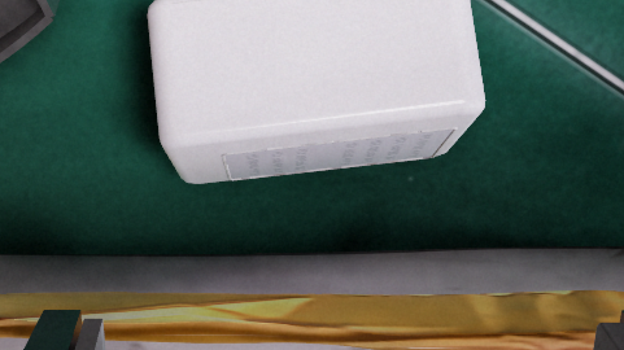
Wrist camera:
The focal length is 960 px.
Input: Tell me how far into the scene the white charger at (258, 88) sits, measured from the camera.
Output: 5.6 inches
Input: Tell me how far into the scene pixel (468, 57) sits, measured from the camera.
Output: 5.7 inches
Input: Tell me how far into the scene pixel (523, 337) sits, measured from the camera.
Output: 5.9 inches
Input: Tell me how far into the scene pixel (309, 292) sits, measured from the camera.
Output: 6.7 inches
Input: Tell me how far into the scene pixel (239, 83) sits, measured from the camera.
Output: 5.6 inches
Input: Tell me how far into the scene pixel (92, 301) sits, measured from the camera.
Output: 6.2 inches
